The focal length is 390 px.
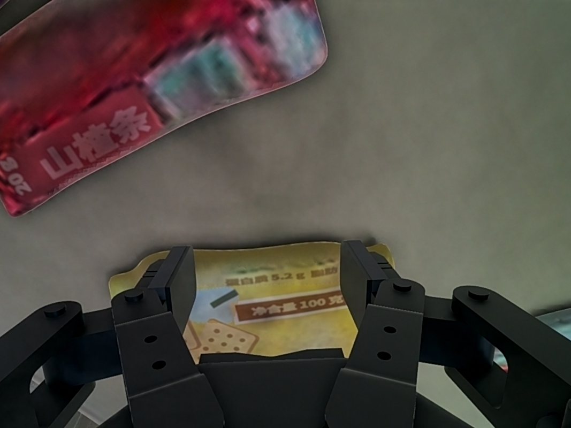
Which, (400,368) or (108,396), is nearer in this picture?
(400,368)

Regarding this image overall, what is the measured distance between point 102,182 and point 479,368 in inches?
6.71

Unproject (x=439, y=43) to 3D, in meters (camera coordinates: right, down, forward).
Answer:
(0.066, -0.073, 0.169)

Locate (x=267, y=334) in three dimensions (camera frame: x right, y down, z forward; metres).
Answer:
(-0.010, 0.063, 0.202)

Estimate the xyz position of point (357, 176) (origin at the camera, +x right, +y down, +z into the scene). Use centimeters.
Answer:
(3.5, -1.8, 19.3)

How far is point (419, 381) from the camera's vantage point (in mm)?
258

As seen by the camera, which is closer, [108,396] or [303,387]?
[303,387]

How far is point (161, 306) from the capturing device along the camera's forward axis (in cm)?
10.0

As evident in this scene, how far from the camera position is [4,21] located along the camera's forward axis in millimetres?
154

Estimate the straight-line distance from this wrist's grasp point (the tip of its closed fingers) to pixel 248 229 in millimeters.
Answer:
54

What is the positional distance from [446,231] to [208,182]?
12.7 centimetres

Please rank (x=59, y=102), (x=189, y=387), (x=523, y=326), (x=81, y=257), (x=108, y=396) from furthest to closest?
(x=108, y=396) → (x=81, y=257) → (x=59, y=102) → (x=523, y=326) → (x=189, y=387)

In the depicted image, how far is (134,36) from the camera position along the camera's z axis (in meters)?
0.14

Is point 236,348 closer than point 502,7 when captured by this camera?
No

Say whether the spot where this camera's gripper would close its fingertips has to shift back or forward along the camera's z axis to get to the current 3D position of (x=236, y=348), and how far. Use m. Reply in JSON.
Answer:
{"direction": "forward", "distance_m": 0.055}

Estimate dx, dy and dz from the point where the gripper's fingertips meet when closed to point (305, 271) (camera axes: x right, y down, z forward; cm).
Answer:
(1.6, 0.7, 4.1)

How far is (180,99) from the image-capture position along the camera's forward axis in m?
0.16

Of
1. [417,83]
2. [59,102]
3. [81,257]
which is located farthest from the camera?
[81,257]

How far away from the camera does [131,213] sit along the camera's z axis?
193 millimetres

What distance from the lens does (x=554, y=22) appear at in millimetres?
168

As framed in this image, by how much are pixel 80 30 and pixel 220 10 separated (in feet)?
0.17

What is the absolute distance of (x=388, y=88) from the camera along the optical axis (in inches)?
6.91

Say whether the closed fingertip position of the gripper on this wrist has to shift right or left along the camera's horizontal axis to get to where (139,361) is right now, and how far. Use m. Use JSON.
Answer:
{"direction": "left", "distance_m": 0.020}

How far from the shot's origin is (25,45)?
0.478 feet

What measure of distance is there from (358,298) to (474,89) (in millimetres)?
116

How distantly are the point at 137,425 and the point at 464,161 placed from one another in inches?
7.26

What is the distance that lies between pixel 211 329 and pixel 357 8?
16.3 centimetres
